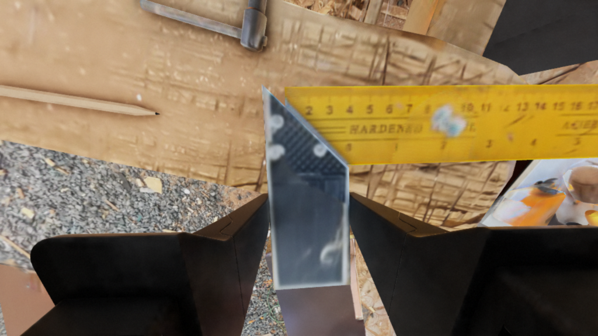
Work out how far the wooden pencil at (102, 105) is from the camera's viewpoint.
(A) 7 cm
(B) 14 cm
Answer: (B) 14 cm
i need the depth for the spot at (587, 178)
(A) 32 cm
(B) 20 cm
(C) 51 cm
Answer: (C) 51 cm
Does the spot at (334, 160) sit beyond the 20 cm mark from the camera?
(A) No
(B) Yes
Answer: (A) No
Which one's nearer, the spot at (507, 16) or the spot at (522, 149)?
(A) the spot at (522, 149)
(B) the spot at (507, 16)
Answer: (A) the spot at (522, 149)
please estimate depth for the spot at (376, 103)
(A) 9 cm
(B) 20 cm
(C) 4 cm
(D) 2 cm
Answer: (A) 9 cm
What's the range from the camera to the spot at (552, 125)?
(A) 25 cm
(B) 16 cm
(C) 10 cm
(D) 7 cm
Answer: (C) 10 cm
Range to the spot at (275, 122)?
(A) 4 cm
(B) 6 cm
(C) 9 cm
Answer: (C) 9 cm
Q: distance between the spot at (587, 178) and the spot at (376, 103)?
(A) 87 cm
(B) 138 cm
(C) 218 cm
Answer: (A) 87 cm
